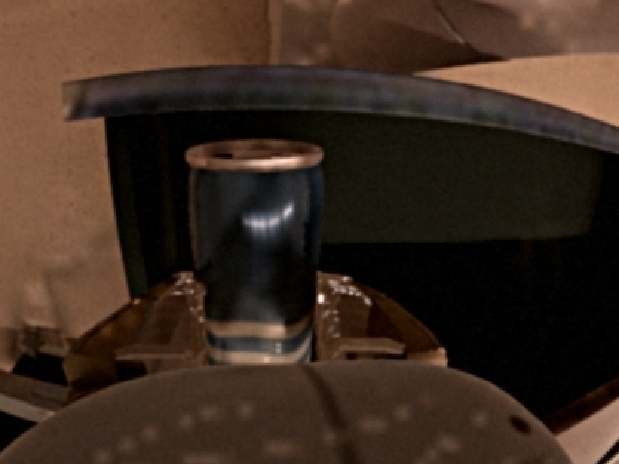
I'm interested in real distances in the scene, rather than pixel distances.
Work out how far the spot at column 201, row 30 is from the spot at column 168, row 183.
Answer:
Roughly 27.1 inches
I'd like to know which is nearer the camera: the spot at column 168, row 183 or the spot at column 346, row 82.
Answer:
The spot at column 346, row 82
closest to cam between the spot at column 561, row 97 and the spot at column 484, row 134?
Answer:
The spot at column 484, row 134
